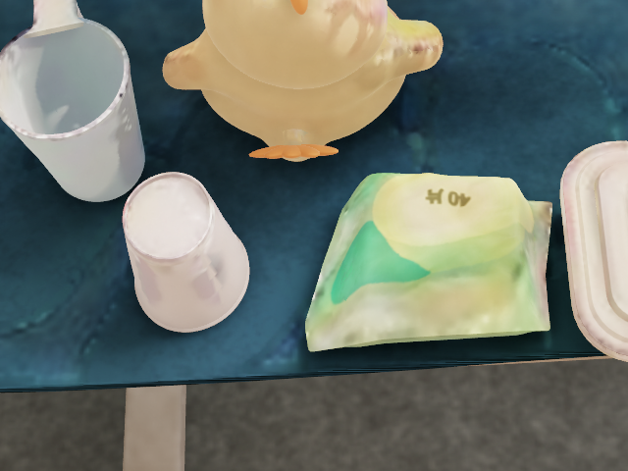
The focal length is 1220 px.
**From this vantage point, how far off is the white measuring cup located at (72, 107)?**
Estimated at 775 mm.

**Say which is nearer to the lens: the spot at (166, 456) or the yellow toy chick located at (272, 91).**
The yellow toy chick located at (272, 91).

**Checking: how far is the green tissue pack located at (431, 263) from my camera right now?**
Roughly 702 mm from the viewpoint.

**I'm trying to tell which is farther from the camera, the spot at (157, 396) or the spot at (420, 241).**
Probably the spot at (157, 396).

